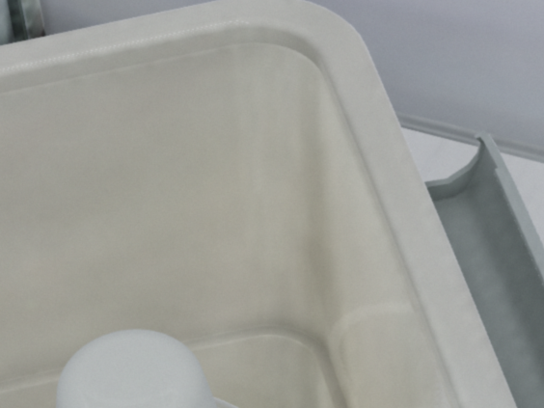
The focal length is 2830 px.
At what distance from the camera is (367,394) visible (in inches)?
28.18

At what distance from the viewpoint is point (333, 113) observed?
694 mm

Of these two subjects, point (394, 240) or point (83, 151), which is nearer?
point (394, 240)

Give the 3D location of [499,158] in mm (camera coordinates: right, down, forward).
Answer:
(54, -11, 678)

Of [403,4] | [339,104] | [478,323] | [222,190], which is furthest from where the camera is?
[403,4]

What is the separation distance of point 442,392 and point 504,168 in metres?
0.074

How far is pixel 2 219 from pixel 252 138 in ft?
0.222

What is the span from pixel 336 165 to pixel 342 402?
3.05 inches

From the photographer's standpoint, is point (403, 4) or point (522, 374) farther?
point (403, 4)

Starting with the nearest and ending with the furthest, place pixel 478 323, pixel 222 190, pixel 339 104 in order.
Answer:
pixel 478 323 → pixel 339 104 → pixel 222 190

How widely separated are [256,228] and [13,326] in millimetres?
70

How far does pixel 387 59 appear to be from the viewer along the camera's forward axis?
0.940 m

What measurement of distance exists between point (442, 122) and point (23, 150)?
0.814ft

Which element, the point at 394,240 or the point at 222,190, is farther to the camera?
the point at 222,190

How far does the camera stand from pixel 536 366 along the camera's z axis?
654 mm

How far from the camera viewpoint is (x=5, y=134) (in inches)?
28.14

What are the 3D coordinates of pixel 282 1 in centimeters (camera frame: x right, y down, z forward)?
(0.3, -5.1, 71.3)

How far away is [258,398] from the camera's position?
0.785m

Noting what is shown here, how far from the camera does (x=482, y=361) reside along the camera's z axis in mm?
616

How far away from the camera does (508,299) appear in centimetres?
67.0

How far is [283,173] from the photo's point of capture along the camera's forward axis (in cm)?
73.7

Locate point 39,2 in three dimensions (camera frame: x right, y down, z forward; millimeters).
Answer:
(-81, -70, 985)

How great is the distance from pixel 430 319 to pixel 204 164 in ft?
0.407
